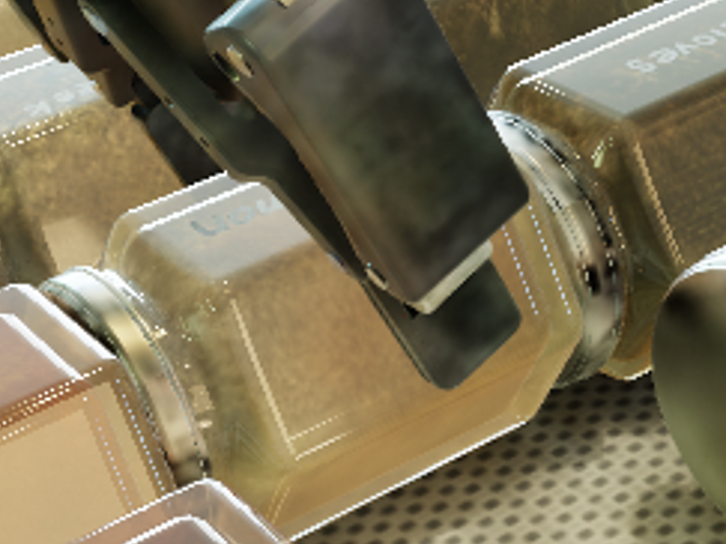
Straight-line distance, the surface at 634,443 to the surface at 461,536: 48 mm.
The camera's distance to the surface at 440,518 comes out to 400 mm.
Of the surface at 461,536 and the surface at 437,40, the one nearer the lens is the surface at 437,40.
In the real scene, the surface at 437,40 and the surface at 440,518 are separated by 146 mm, point to point.
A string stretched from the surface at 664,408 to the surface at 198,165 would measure 111 mm.
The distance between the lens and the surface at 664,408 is 388 mm.
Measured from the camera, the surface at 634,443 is 417 mm away.
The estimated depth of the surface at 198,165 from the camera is 404 mm.
